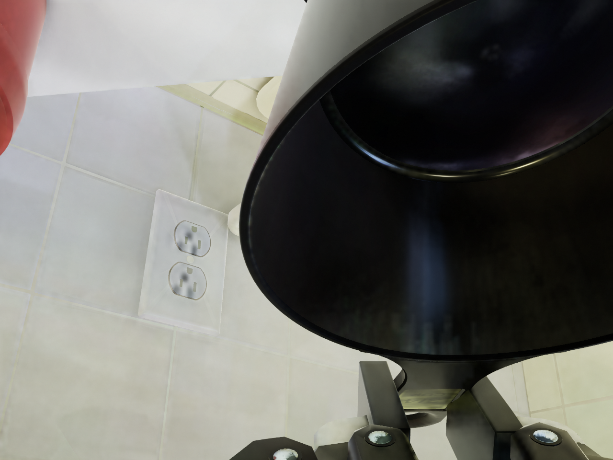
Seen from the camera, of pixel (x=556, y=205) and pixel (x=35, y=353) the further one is pixel (x=35, y=353).
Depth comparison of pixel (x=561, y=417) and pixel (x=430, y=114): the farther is pixel (x=561, y=417).
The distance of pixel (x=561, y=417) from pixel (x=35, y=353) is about 22.5 inches.
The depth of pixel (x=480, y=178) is 5.4 inches.
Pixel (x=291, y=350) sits 22.4 inches from the camera.
